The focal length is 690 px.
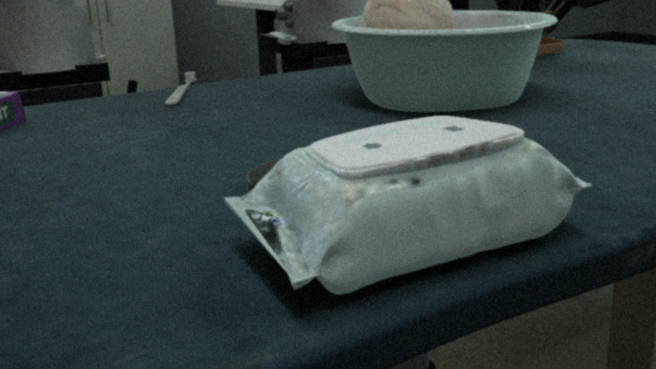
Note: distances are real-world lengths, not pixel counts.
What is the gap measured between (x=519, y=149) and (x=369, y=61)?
388 mm

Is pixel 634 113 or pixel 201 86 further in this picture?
pixel 201 86

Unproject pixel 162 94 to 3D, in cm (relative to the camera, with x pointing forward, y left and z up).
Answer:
(92.4, 22.2, 12.1)

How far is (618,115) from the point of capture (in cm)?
72.1

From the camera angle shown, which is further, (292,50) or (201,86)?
(292,50)

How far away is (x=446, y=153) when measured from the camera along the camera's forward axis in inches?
14.69

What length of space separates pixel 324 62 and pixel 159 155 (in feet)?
2.046

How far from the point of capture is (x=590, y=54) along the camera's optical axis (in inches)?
44.32

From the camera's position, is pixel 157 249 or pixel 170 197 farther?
pixel 170 197

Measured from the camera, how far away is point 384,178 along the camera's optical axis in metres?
0.359

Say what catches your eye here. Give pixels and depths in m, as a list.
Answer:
- wet wipes pack [463, 188]: 0.370 m
- pale basin [500, 65]: 0.731 m

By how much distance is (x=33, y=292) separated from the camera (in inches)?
14.98

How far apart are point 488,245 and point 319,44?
869 millimetres

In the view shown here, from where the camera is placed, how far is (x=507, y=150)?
15.52 inches

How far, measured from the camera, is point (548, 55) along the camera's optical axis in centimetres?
113.2

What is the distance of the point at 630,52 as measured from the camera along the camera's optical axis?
3.705 feet

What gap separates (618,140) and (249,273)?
0.400m

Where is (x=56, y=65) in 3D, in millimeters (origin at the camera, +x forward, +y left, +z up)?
(1013, 401, 175)
